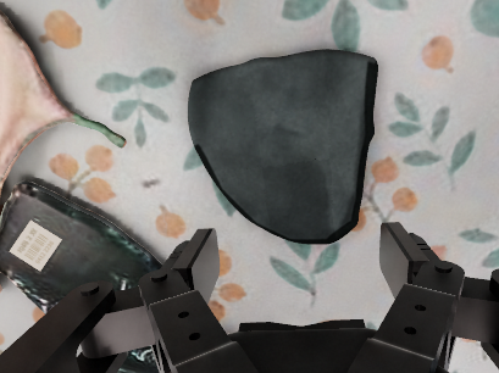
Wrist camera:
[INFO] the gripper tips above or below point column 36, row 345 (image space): above
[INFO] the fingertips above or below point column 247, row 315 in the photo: above
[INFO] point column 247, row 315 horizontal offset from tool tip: 4.3 cm to the left
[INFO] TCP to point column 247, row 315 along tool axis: 12.8 cm
